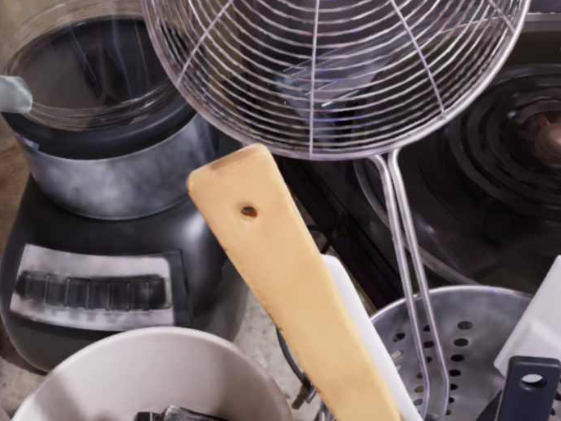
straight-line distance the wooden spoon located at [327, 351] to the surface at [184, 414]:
0.21 metres
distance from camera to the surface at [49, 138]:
0.40 metres
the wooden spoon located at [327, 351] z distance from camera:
0.25 metres
